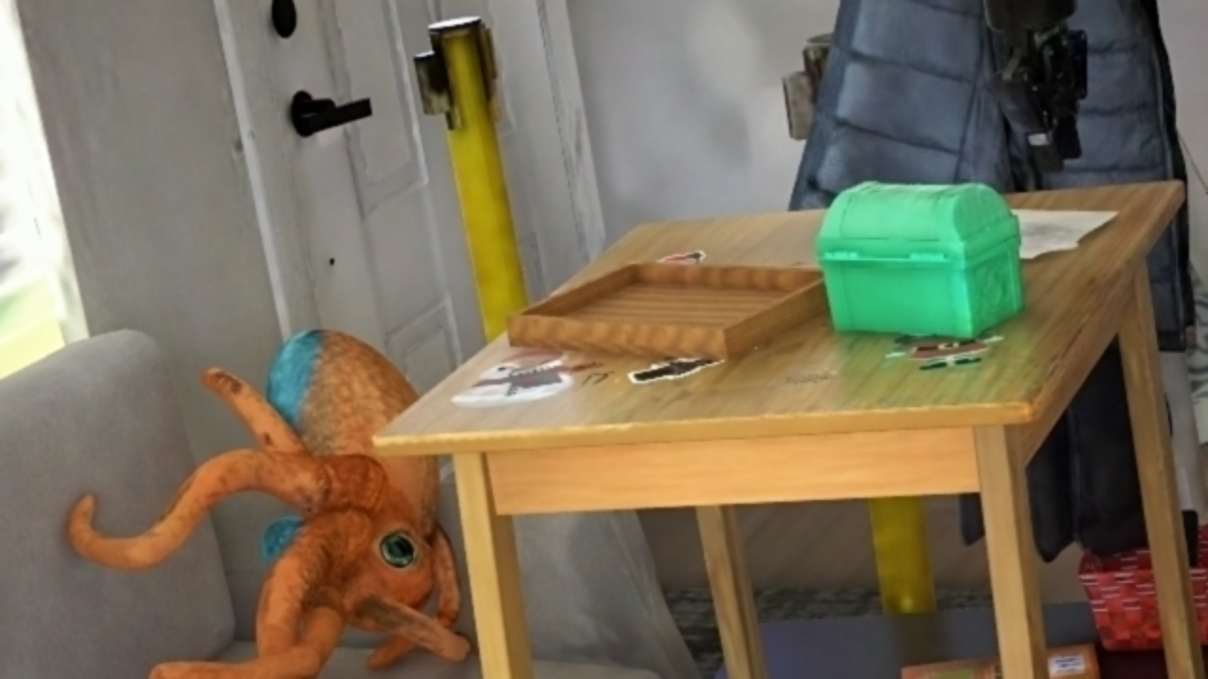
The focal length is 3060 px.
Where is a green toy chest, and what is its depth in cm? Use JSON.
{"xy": [869, 249], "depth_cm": 231.4}
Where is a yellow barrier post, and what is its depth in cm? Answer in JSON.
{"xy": [467, 74], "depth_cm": 388.7}
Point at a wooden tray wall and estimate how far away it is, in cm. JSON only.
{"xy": [633, 329], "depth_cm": 238.5}
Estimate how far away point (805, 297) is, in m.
2.395
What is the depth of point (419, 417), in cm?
232.2
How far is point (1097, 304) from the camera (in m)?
2.307
